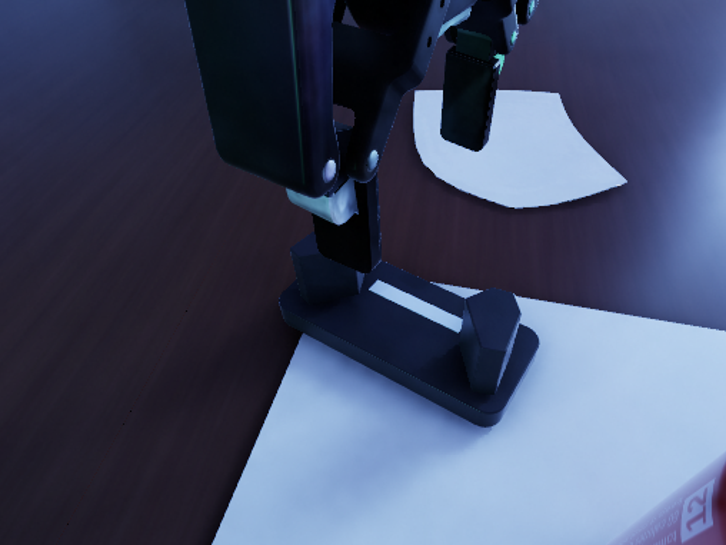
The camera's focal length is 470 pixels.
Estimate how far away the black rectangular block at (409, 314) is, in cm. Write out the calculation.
Actual span ≈ 13.2 cm
Opposite edges: (290, 250), (525, 376)
Span in the image = √((525 - 290)² + (376 - 250)²) = 267 px
Depth = focal length × actual span / span in the image = 470 × 13.2 / 267 = 23.2 cm
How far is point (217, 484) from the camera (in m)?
0.216
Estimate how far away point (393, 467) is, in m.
0.217
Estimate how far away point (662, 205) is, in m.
0.370
